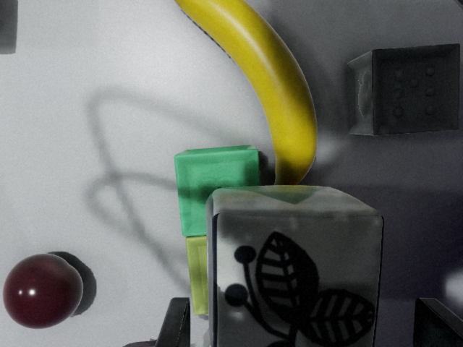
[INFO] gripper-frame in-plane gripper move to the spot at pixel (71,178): 5.9 inches left and 1.3 inches up
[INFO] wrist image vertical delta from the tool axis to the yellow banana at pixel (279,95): 3.7 inches up
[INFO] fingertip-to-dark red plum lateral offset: 6.4 inches left
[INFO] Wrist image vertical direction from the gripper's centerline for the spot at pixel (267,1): Up
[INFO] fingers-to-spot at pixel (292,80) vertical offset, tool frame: 4.1 inches up
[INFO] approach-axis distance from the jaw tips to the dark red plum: 4.2 inches
